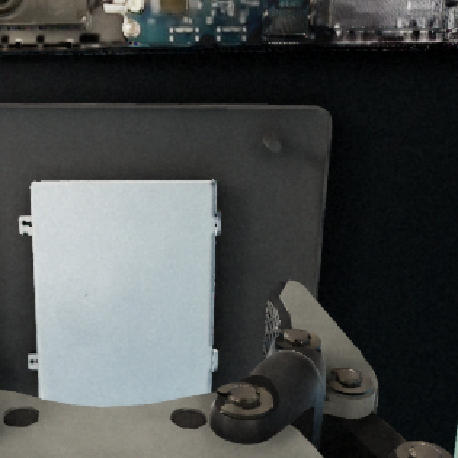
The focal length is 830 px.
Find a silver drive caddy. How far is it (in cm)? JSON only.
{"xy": [125, 250], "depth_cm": 33.3}
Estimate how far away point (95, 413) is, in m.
0.129
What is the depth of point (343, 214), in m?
0.338
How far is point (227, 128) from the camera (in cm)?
32.3
